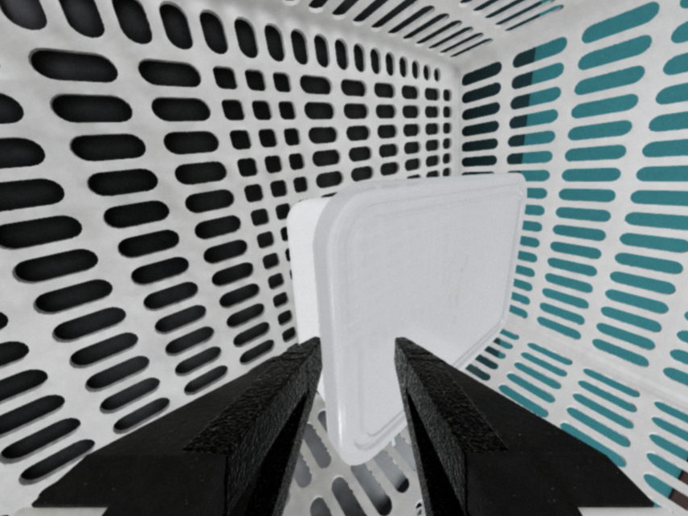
estimated depth of the point at x=235, y=55: 11.9 cm.
closer one (the point at x=68, y=212, the point at x=247, y=226): The point at x=68, y=212.
the point at x=685, y=26 to the point at x=247, y=226 straight line: 55.9 cm.
the point at x=685, y=26 or the point at x=276, y=178 in front: The point at x=276, y=178.
the point at x=145, y=78 z-depth: 10.9 cm.
depth reading for the point at x=251, y=452: 6.3 cm.
range the point at x=251, y=452 to the point at x=68, y=212: 11.4 cm.
